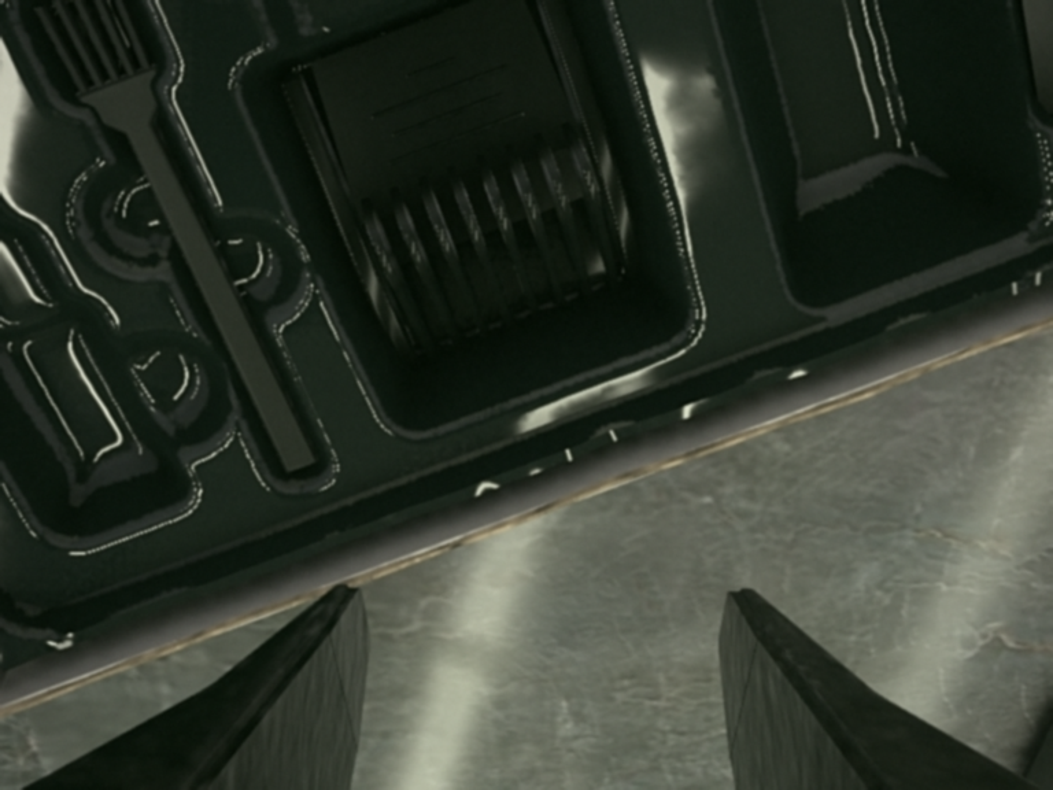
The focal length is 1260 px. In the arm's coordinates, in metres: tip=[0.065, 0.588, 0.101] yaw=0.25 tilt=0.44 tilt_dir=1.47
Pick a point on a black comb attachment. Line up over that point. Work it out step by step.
Black comb attachment: pixel (454, 100)
Spot straight below the gripper: (459, 299)
Gap right in the image: about 0.000 m
Gap up in the image: about 0.036 m
Image right, in the arm's axes = (cos(yaw), sin(yaw)) = (cos(0.25), sin(0.25)) = (0.969, 0.247)
Image up, in the arm's axes = (-sin(yaw), cos(yaw)) = (-0.247, 0.969)
Move = gap right * image right + gap up * image up = 0.000 * (0.969, 0.247) + 0.036 * (-0.247, 0.969) = (-0.009, 0.035) m
New position = tip + move = (0.065, 0.588) + (-0.009, 0.035) = (0.056, 0.623) m
Length of the move = sqrt((-0.009)^2 + 0.035^2) = 0.036 m
Lined up already (within 0.02 m)? 0.036 >= 0.02, so no
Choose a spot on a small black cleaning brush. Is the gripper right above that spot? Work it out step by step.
Small black cleaning brush: pixel (241, 336)
Spot straight below the gripper: (459, 299)
Gap right in the image: about -0.035 m
Gap up in the image: about 0.003 m
Image right, in the arm's axes = (cos(yaw), sin(yaw)) = (cos(0.25), sin(0.25)) = (0.969, 0.247)
Image up, in the arm's axes = (-sin(yaw), cos(yaw)) = (-0.247, 0.969)
Move = gap right * image right + gap up * image up = -0.035 * (0.969, 0.247) + 0.003 * (-0.247, 0.969) = (-0.035, -0.006) m
New position = tip + move = (0.065, 0.588) + (-0.035, -0.006) = (0.030, 0.582) m
Length of the move = sqrt((-0.035)^2 + (-0.006)^2) = 0.036 m
Lined up (within 0.02 m)? 0.036 >= 0.02, so no
